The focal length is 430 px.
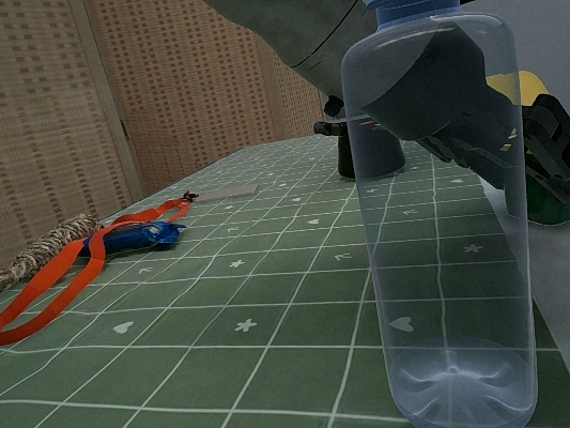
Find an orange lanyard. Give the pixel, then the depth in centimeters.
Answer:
(16, 307), 36.9 centimeters

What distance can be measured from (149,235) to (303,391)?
0.304 meters

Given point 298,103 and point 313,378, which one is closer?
point 313,378

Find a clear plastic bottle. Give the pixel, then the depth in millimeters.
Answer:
(450, 168), 122 millimeters

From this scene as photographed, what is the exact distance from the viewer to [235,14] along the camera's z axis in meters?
0.228

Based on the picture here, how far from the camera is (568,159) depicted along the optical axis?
0.259 metres

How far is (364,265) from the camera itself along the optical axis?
0.321 metres

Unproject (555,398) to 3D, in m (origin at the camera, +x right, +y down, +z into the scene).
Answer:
(0.108, 0.073, 0.169)

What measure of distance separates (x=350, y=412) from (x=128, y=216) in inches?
17.78

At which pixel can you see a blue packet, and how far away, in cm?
(163, 232), 47.5 cm

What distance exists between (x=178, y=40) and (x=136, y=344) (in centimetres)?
117.5

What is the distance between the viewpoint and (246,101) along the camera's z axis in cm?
135.7

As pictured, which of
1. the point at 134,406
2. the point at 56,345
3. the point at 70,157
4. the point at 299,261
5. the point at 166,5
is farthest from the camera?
the point at 166,5

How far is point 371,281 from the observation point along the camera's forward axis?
294mm

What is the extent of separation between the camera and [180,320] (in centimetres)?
29.9

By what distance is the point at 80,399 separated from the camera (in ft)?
0.771

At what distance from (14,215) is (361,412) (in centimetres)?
71.8

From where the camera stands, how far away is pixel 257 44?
1321mm

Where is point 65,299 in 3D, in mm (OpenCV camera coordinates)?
(-185, 72, 368)

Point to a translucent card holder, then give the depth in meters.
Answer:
(237,189), 0.660 meters

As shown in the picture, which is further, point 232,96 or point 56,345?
point 232,96
